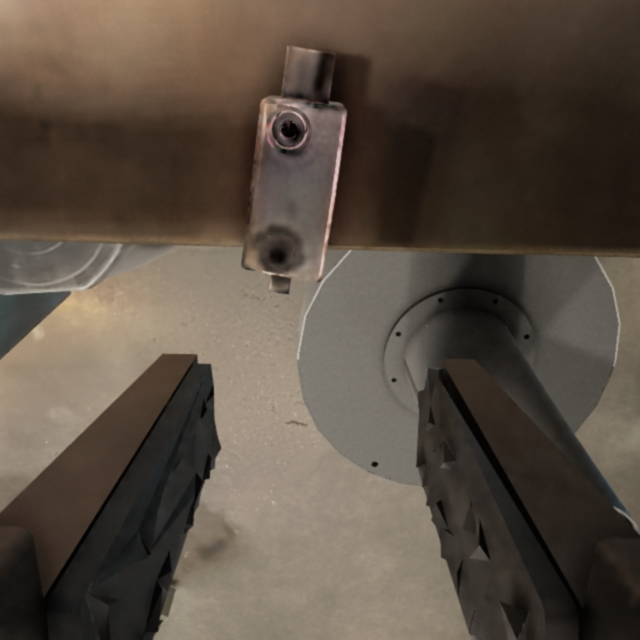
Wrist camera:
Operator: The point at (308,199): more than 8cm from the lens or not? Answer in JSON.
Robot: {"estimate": true}
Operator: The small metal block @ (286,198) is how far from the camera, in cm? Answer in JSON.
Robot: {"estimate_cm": 12.1}
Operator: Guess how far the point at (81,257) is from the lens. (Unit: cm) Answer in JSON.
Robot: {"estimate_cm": 72.2}
